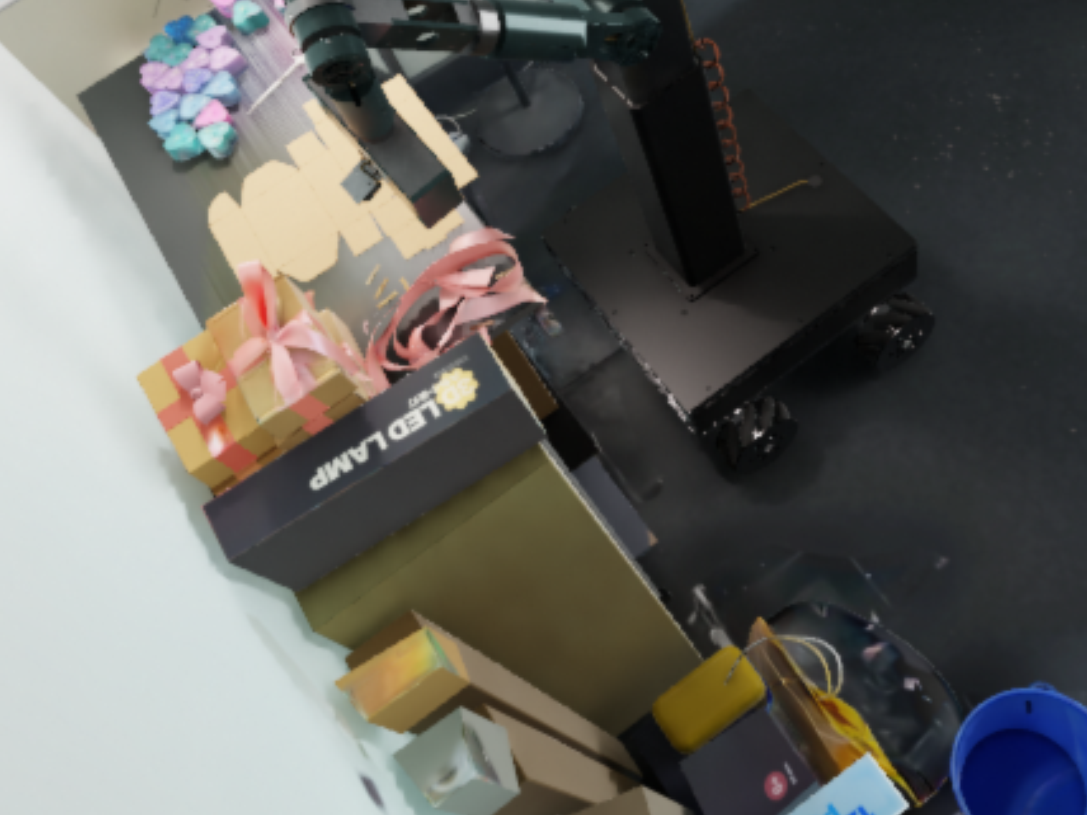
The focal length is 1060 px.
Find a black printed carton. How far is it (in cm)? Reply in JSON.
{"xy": [463, 437], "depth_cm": 101.0}
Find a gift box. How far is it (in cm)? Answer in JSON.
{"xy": [283, 346], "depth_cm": 95.5}
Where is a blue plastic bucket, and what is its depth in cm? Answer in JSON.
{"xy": [1067, 813], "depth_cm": 176.9}
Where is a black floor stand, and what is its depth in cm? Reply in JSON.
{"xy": [537, 128], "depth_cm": 268.3}
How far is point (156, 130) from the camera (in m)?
1.32
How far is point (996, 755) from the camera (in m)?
1.83
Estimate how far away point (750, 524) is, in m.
2.12
